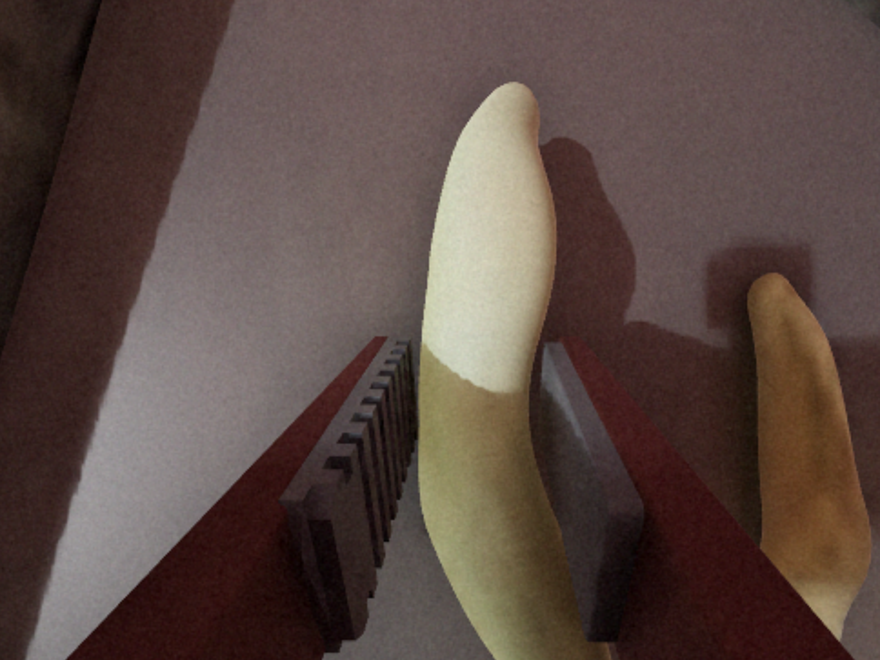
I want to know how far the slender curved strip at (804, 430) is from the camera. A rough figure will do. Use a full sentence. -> In this image, the depth of the slender curved strip at (804, 430) is roughly 12 centimeters.
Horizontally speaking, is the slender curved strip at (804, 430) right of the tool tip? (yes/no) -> yes
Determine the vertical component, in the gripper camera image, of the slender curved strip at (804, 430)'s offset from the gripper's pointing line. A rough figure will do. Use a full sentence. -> Viewed through the wrist-mounted camera, the slender curved strip at (804, 430) is displaced vertically from the gripper's boresight by 3 centimeters down.
